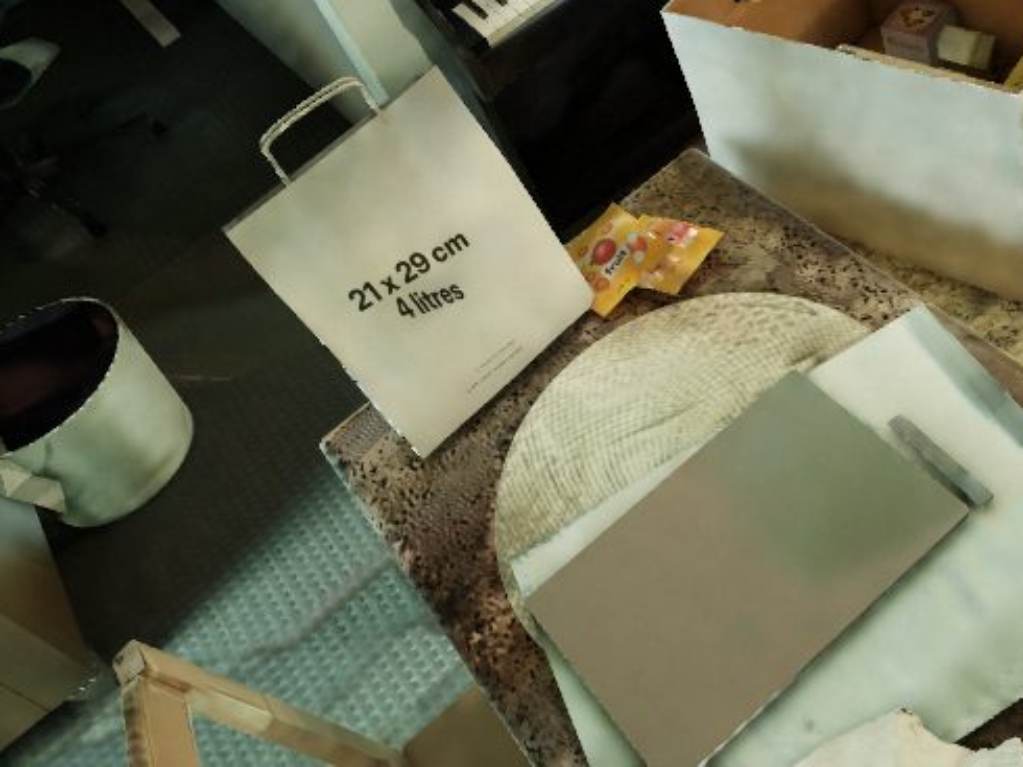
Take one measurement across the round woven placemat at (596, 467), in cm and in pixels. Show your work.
Physical size ≈ 34.3 cm
Edge pixels: (498, 562), (776, 294)
Size in the image = √((776 - 498)² + (562 - 294)²) = 386 px
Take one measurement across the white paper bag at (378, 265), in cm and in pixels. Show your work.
Physical size ≈ 21.9 cm
Edge pixels: (309, 326), (503, 157)
Size in the image = √((503 - 309)² + (326 - 157)²) = 257 px
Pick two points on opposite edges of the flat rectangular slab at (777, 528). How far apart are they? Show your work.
Physical size ≈ 29.7 cm
Edge pixels: (597, 698), (878, 434)
Size in the image = √((878 - 597)² + (698 - 434)²) = 386 px
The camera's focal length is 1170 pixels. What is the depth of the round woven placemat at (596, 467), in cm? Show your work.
Distance from the camera = focal length × physical size / size in the image = 1170 × 34.3 / 386 = 104.0 cm
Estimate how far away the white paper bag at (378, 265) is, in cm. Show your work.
Distance from the camera = focal length × physical size / size in the image = 1170 × 21.9 / 257 = 99.7 cm
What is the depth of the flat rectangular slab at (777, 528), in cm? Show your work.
Distance from the camera = focal length × physical size / size in the image = 1170 × 29.7 / 386 = 90.0 cm
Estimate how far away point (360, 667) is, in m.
2.097
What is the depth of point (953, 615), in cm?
83.2
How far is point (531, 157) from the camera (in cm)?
258.5
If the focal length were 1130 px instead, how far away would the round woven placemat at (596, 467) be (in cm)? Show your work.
Distance from the camera = focal length × physical size / size in the image = 1130 × 34.3 / 386 = 100.4 cm
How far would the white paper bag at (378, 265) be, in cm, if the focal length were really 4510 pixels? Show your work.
Distance from the camera = focal length × physical size / size in the image = 4510 × 21.9 / 257 = 384.3 cm
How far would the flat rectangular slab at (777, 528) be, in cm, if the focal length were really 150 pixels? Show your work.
Distance from the camera = focal length × physical size / size in the image = 150 × 29.7 / 386 = 11.5 cm
